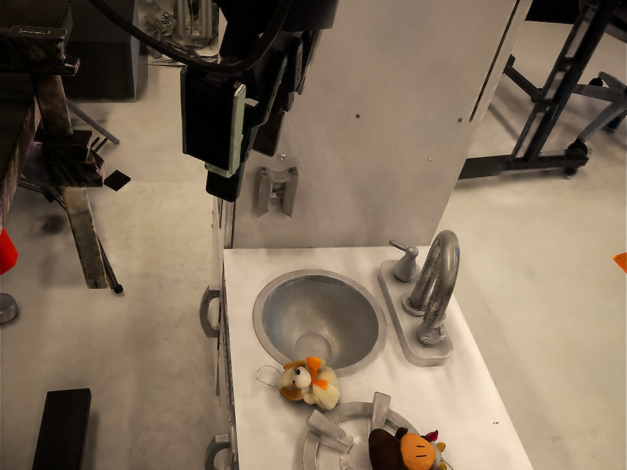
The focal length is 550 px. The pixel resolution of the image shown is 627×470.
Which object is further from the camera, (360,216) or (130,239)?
(130,239)

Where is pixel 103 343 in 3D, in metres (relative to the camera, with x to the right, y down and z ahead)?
(-0.418, 0.216, 1.089)

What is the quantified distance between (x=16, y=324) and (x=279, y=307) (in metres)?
0.671

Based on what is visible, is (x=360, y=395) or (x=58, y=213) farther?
(x=58, y=213)

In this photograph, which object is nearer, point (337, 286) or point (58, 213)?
point (337, 286)

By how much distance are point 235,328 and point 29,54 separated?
1.233 ft

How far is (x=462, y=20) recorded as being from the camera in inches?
22.07

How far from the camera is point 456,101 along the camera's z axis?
2.065 ft

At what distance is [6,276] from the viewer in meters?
1.170

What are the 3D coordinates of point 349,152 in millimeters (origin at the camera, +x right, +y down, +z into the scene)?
(43, -99, 654)

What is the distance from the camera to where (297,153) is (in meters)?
0.642

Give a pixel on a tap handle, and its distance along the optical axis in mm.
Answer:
(405, 272), 697 mm

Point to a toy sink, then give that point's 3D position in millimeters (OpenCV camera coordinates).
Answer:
[309, 298], at (-5, 85, 734)

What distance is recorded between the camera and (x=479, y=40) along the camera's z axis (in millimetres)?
580

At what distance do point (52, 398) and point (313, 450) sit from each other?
59.2 centimetres

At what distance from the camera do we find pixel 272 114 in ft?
1.267

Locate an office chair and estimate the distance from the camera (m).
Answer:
[615,108], 1.879 m

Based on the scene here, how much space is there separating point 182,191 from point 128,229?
19.4cm

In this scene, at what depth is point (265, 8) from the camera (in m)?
0.273

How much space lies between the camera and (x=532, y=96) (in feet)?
5.135

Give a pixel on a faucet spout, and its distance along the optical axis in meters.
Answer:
(440, 271), 0.542 meters
